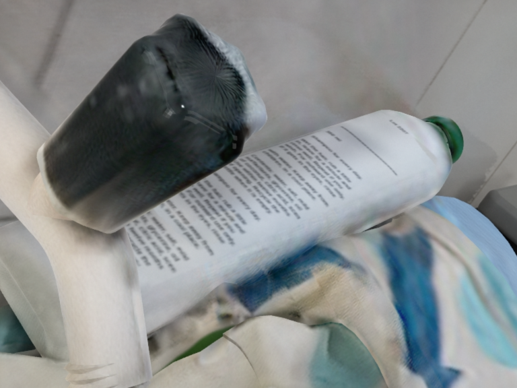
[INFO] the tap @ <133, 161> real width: 0.9 inches.
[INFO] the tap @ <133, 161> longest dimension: 1.7 inches.
